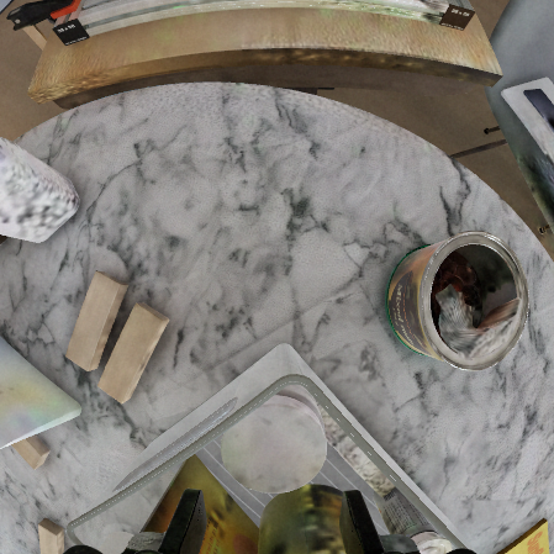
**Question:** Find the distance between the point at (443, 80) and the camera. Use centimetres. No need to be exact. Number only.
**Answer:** 33

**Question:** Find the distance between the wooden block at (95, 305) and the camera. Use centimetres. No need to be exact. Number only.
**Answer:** 22

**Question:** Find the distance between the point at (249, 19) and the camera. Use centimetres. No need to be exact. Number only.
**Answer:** 28

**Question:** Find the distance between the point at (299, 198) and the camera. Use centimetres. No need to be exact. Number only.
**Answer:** 24

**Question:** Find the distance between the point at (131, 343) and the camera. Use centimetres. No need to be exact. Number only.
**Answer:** 22

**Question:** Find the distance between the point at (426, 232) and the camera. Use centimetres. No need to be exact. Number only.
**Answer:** 24

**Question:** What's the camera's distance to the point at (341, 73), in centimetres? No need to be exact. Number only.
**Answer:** 34

